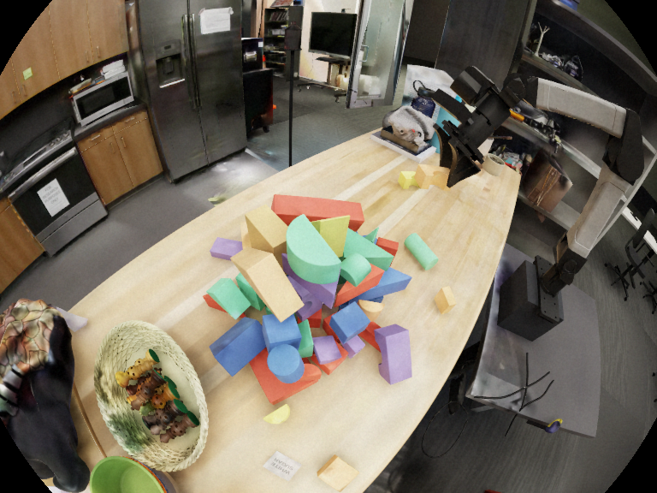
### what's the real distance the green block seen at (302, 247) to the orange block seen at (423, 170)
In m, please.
0.332 meters

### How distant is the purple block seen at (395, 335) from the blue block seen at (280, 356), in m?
0.152 meters

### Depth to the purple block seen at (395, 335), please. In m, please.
0.315 meters

